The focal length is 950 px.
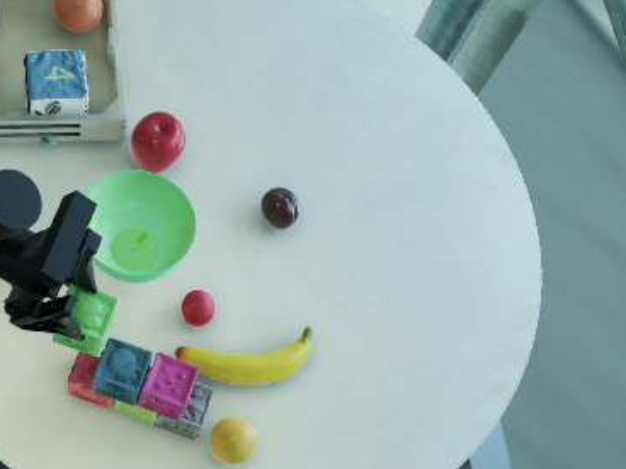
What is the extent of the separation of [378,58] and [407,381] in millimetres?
531

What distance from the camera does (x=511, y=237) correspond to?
4.683 feet

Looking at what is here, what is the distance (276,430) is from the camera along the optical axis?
120.6cm

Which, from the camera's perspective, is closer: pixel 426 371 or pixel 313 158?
pixel 426 371

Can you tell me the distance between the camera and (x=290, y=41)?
4.910 ft

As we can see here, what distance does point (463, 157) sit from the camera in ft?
4.834

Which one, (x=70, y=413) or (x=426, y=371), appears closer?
(x=70, y=413)

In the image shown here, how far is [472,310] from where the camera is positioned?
1356 mm

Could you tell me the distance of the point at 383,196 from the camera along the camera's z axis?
1407 millimetres

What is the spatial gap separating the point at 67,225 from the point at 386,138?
0.696m

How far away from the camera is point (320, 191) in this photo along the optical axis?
138.6 cm

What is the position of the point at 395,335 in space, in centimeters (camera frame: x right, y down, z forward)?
(11.3, 13.9, 130.9)

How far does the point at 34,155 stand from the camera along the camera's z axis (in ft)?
4.272

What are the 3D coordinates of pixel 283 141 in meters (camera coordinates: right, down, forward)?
(-0.044, -0.136, 1.409)

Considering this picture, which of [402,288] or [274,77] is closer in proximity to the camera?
[402,288]

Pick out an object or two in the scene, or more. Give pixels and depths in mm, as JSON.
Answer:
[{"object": "dark teal block", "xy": [114, 381], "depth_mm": 1074}, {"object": "pink block", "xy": [164, 376], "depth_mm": 1095}, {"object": "blue number cube", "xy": [55, 92], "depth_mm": 1253}, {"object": "green block", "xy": [94, 327], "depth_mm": 995}]

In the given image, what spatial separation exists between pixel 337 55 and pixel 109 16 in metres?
0.356

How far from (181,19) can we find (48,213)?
1.290 feet
